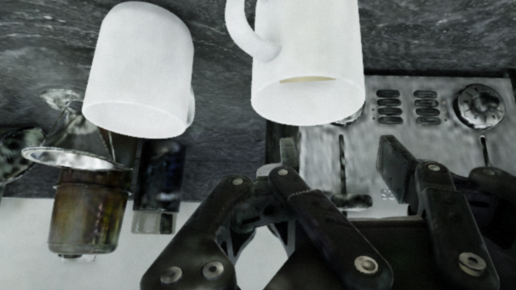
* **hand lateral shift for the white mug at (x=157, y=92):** Left: 12 cm
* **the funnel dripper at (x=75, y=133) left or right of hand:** Left
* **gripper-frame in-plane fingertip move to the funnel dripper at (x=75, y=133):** Left: 29 cm, down: 7 cm
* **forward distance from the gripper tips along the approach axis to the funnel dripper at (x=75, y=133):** 20 cm
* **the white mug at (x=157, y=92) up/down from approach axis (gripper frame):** Up: 2 cm
